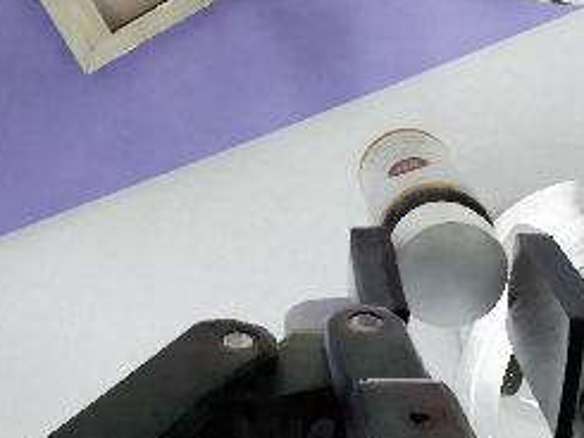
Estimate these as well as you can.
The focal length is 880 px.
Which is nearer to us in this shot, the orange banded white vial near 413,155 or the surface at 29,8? the orange banded white vial near 413,155
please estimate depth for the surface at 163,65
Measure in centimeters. approx. 30.0 cm
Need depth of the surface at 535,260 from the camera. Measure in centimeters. approx. 15.5 cm
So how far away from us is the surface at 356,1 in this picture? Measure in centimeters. approx. 29.3 cm
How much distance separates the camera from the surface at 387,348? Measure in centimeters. approx. 11.9 cm
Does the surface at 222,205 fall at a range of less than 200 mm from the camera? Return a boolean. false
